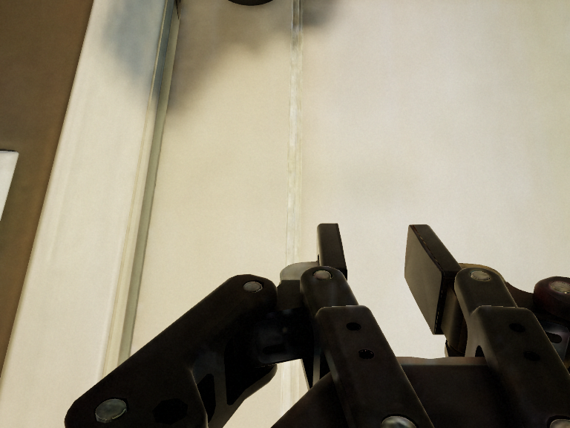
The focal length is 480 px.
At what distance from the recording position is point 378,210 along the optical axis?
37.4 cm

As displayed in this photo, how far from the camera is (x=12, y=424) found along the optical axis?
0.270m

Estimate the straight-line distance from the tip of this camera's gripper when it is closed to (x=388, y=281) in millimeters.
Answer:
191

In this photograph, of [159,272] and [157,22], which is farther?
[157,22]

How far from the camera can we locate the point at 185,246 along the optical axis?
1.104 ft

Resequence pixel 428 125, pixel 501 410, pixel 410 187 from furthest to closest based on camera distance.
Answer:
pixel 428 125, pixel 410 187, pixel 501 410

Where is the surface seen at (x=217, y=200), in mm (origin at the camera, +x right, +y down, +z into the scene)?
(-50, -10, 352)

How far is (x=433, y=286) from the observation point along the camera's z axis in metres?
0.140

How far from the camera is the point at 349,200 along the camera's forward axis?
1.232ft

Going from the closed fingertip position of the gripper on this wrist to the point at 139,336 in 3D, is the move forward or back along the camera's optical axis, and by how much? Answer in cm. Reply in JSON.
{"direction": "forward", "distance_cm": 13.9}

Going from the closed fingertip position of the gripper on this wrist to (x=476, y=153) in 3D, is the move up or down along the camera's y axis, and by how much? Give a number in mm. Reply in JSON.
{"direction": "up", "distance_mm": 63}

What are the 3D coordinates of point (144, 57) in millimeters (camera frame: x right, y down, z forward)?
(-114, -126, 387)

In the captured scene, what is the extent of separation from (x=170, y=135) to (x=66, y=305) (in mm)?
145

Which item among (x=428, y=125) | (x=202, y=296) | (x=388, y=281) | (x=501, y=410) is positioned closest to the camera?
(x=501, y=410)

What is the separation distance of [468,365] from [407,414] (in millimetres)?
29

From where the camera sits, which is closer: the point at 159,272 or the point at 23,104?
the point at 159,272

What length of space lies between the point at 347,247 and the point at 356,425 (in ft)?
0.949

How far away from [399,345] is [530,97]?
0.858ft

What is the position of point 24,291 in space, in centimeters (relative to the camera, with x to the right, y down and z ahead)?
(-16.3, 4.9, 30.0)

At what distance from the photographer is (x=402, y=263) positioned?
359 millimetres

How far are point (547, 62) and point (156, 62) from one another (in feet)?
1.175

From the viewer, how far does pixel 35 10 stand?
40.2 centimetres

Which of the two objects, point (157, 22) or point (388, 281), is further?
point (157, 22)

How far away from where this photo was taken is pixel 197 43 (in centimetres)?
40.9

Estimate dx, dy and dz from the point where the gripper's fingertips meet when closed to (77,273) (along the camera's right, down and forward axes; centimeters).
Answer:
(-16.6, 2.7, 14.0)

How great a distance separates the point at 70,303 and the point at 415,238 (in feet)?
0.773

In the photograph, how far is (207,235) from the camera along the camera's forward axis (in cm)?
34.1
